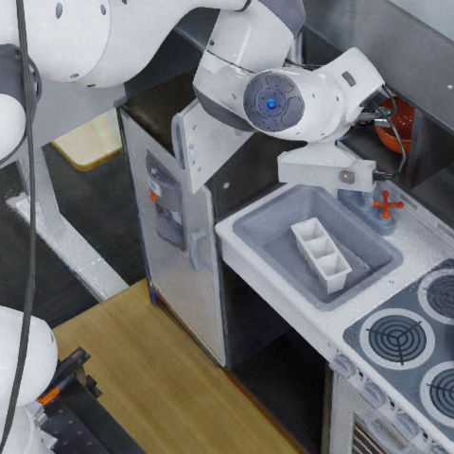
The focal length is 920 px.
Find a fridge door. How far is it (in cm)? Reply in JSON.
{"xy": [162, 190], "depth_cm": 163.5}
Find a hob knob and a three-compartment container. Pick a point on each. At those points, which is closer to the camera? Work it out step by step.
Hob knob: at (404, 423), depth ~ 138.2 cm
Three-compartment container: at (309, 234), depth ~ 162.9 cm
Comparison: 138.2 < 162.9
Closer: hob knob
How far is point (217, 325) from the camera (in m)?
1.814
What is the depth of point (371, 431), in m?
1.458
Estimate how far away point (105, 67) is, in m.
0.912
